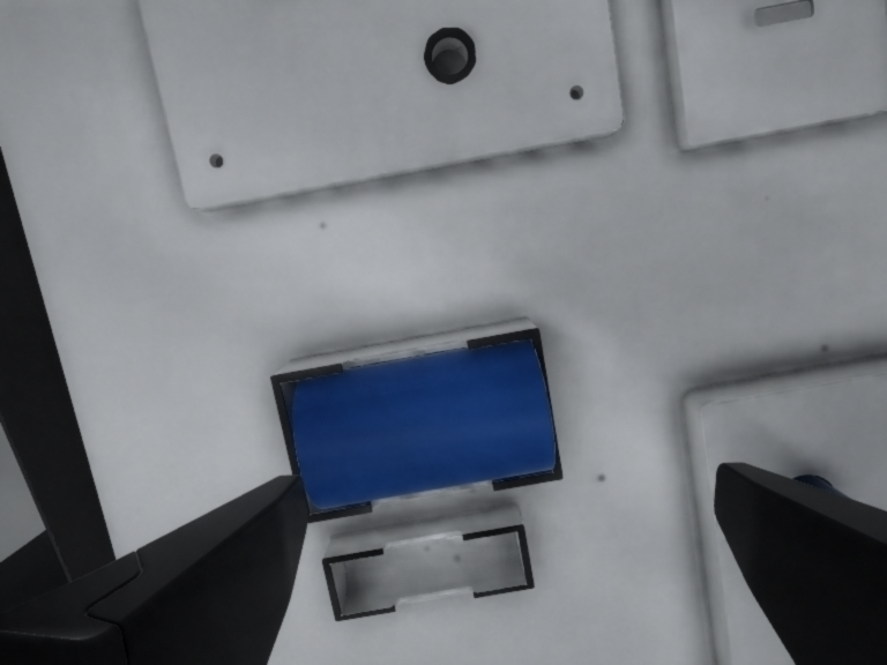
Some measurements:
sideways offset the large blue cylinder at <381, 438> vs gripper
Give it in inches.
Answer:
left: 1.0 inches
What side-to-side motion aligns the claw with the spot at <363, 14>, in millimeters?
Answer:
left: 32 millimeters
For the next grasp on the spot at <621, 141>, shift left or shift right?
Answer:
right
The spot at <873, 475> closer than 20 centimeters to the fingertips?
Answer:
yes
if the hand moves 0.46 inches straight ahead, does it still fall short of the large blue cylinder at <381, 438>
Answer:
yes
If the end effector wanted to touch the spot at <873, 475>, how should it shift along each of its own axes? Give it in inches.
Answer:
right: 3.9 inches, down: 0.7 inches, forward: 1.8 inches
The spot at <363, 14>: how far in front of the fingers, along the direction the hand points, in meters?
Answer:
~0.058 meters
